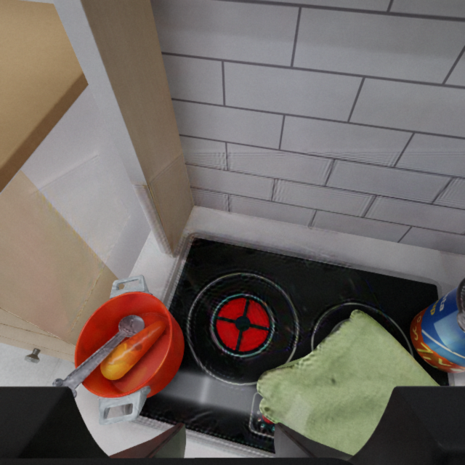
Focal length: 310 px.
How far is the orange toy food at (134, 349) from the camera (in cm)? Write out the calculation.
Actual size ≈ 2.0 cm
Endpoints: (125, 340), (141, 356)
Apparent size = √((141 - 125)² + (356 - 340)²) = 23 px
Distance from the camera = focal length × actual size / apparent size = 310 × 2.0 / 23 = 27.0 cm
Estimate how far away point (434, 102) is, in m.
0.214
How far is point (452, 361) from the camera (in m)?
0.252
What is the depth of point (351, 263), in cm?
33.4
